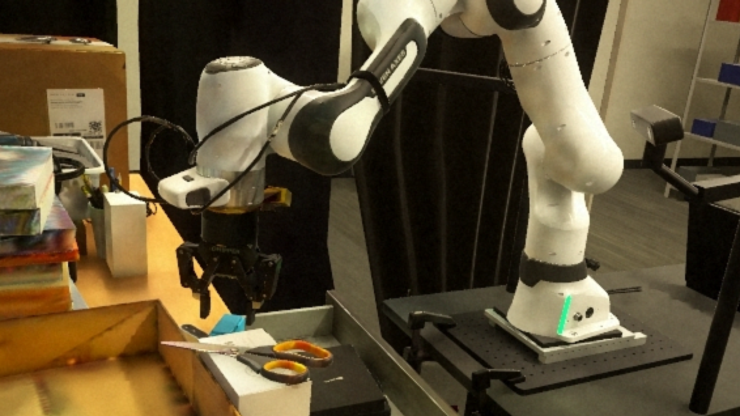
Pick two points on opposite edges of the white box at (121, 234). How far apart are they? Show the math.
Real span ≈ 6.6 cm
Opposite edges: (106, 235), (146, 233)
Span in pixels = √((146 − 106)² + (235 − 233)²) = 40 px
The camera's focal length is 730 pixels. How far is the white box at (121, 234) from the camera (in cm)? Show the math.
Depth = focal length × real span ÷ span in pixels = 730 × 6.6 ÷ 40 = 120.5 cm
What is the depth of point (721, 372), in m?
1.427
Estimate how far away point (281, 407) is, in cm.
77.0
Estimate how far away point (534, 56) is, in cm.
119.6
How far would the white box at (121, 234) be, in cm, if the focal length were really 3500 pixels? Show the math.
Depth = focal length × real span ÷ span in pixels = 3500 × 6.6 ÷ 40 = 577.5 cm
